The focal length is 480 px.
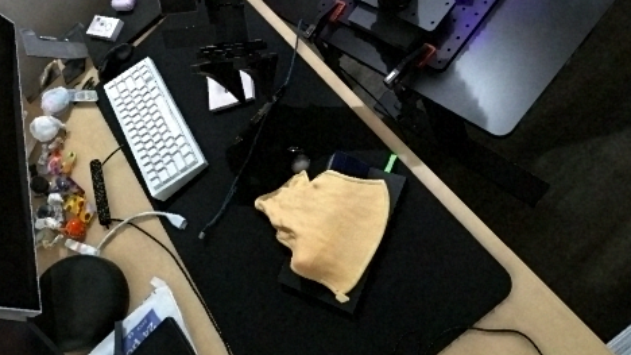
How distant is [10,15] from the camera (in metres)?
1.189

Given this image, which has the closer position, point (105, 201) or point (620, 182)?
point (105, 201)

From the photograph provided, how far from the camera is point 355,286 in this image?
0.702m

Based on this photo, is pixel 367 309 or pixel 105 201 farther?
pixel 105 201

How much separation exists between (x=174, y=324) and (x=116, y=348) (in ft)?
0.391

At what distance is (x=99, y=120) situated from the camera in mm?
1074

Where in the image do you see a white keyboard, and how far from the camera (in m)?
(170, 157), 0.909 m

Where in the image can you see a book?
[353,303]

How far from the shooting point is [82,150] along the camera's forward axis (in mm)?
1063

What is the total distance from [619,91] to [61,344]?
1531mm

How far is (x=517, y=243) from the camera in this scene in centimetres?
135.8

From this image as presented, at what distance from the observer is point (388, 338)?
67.6 centimetres

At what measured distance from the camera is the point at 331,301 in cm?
70.9

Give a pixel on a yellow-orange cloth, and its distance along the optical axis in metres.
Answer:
[339,250], 0.698 metres

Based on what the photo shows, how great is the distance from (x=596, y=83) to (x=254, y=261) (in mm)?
1194

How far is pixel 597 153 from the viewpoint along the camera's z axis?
1355 mm

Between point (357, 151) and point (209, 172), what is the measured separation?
290 millimetres

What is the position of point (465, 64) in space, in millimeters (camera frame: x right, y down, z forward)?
(251, -189, 806)

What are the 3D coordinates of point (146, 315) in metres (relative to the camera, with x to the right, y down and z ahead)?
(-0.291, 0.236, 0.822)

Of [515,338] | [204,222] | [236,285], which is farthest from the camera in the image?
[204,222]
